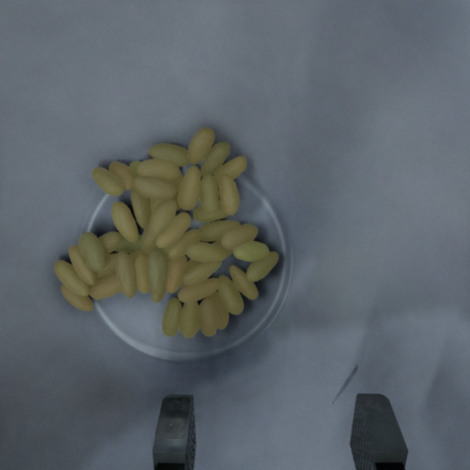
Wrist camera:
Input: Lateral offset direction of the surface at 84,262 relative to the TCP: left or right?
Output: The surface at 84,262? left.
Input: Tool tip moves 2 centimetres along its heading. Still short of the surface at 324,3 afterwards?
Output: yes
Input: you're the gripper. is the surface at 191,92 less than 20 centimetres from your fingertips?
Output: yes
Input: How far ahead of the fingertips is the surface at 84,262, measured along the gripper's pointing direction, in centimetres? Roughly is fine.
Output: I'd say 9 centimetres.
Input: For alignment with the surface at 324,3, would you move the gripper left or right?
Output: I'm going with right.
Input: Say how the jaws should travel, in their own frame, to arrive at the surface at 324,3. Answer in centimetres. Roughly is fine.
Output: The gripper should go 1 centimetre to the right, 10 centimetres up and 4 centimetres forward.
